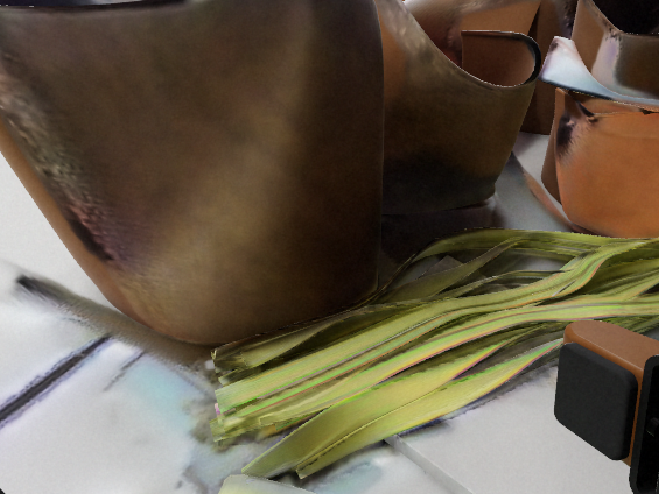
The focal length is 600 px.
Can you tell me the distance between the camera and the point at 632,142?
0.636 metres

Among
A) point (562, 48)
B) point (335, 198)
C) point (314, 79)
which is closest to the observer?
point (314, 79)

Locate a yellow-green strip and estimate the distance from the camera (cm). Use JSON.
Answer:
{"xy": [363, 341], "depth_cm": 55.9}

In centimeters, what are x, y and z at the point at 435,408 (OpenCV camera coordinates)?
(9.3, 14.2, 52.6)

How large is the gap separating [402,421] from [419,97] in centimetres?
28.1

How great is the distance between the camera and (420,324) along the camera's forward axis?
1.906 feet

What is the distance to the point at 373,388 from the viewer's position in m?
0.536

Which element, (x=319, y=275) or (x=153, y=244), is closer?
(x=153, y=244)

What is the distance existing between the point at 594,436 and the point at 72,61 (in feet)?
1.141

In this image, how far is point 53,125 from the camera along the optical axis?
39.5 centimetres

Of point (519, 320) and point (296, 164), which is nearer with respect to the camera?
point (296, 164)

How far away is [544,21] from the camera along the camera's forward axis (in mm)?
869

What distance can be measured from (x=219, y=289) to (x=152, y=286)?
59 millimetres

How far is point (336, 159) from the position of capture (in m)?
0.499

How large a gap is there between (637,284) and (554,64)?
10.53 inches

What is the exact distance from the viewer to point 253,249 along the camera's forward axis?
0.510m

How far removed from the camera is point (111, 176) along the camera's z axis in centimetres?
43.1

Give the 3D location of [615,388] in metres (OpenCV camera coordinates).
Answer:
(0.064, 0.032, 0.133)
